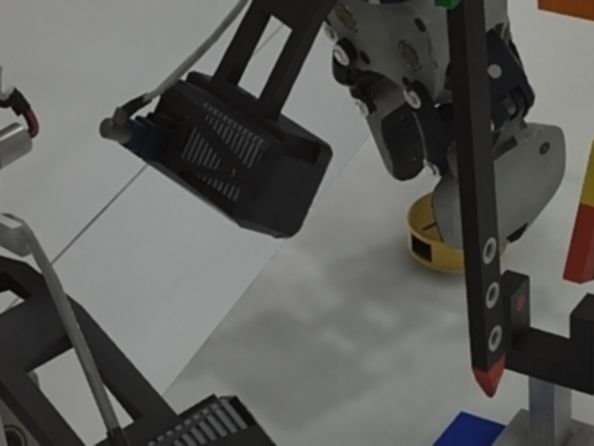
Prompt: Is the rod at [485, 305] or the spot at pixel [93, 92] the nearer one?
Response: The rod at [485, 305].

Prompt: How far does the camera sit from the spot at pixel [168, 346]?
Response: About 2.205 m.

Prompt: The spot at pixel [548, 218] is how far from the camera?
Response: About 1.057 m.

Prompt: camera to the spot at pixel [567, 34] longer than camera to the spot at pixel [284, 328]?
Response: Yes.

